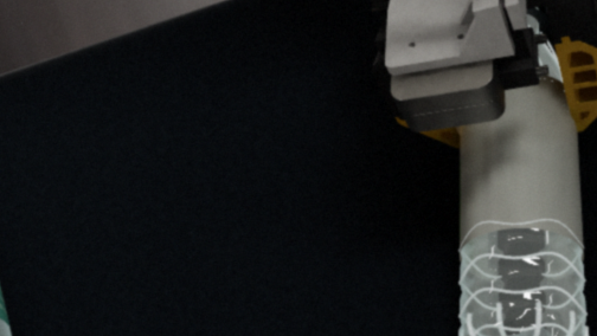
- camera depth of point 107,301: 62 cm
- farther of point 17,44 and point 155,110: Point 17,44
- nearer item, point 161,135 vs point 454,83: Point 454,83
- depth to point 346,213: 62 cm
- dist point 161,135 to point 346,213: 11 cm
